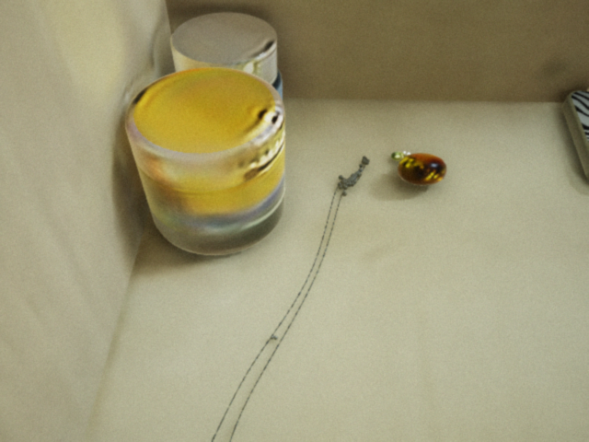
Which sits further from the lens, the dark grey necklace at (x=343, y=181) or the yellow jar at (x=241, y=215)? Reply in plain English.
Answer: The dark grey necklace is further.
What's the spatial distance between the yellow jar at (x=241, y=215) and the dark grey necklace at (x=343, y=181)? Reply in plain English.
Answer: Looks like 6.7 cm.
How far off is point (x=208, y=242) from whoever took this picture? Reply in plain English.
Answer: Maybe 20.8 cm.
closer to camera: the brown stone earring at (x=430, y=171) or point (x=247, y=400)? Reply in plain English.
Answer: Point (x=247, y=400), I think.
